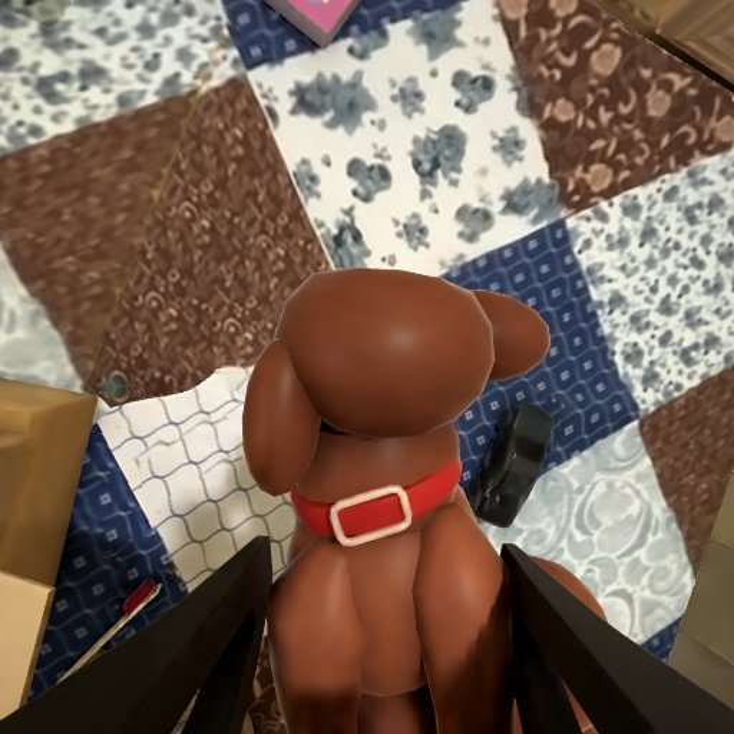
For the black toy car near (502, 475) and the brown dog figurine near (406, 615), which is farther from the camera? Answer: That would be the black toy car.
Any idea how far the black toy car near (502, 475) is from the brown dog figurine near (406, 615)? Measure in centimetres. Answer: Straight line: 27.5 cm.
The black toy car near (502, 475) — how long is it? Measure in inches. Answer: close to 4.1 in
